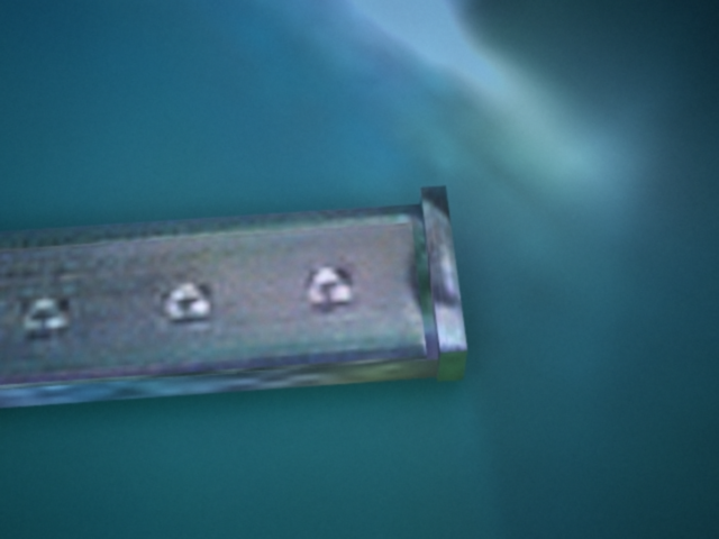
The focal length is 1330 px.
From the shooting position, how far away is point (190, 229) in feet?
0.932

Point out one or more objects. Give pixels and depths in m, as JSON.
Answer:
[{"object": "grey strip", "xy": [54, 298], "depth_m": 0.273}]

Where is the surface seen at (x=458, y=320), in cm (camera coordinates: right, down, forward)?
(2.0, 1.0, 26.7)

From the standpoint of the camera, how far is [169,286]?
10.79 inches

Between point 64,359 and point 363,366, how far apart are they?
60mm

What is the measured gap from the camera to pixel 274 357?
0.266 meters

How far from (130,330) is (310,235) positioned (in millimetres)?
43

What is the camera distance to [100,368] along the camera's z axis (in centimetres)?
26.5

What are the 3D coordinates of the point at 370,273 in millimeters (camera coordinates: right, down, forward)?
(2, 1, 276)

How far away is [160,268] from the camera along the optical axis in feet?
0.906

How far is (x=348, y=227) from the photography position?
28.2 cm

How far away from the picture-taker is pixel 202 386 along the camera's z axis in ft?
0.892

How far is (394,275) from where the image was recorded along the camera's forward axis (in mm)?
275
